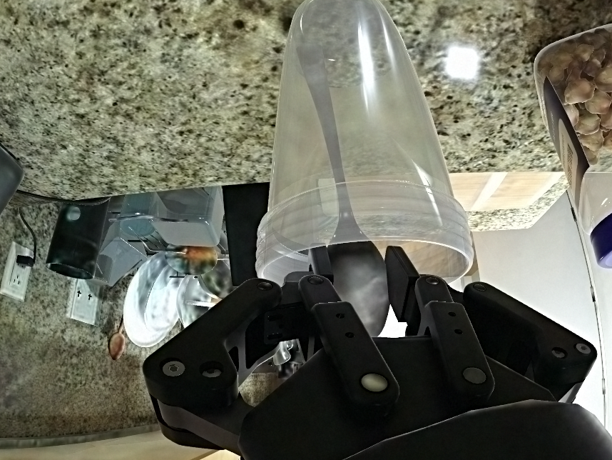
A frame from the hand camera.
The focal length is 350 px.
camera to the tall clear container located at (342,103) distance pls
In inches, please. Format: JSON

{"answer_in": 5.6}

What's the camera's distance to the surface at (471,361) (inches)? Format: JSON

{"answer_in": 3.1}

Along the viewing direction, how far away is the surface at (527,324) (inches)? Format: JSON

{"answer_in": 4.0}

